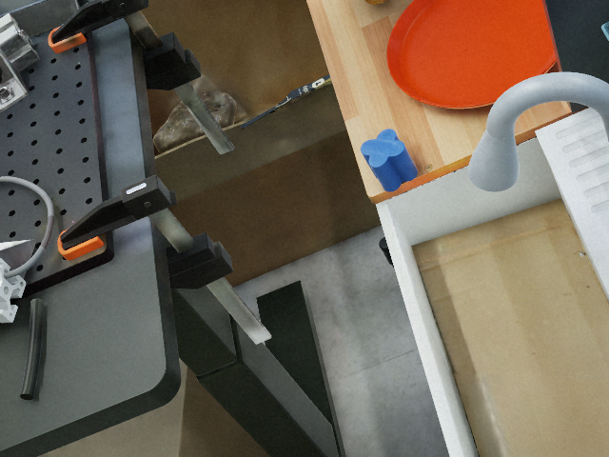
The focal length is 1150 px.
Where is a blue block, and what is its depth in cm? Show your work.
Pixel: (381, 154)
Opposite edges: (376, 138), (402, 181)
Span in pixels = sqrt((402 - 376)**2 + (181 - 138)**2) = 50 px
Real span ~ 4.7 cm
Distance = focal length * real span / span in pixels = 1150 * 4.7 / 50 = 108.1 cm
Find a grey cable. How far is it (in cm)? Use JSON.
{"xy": [15, 181], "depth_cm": 103.7}
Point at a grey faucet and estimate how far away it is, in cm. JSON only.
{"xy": [493, 152], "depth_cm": 82.8}
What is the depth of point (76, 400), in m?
0.887
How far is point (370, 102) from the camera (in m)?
1.138
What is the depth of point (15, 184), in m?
1.043
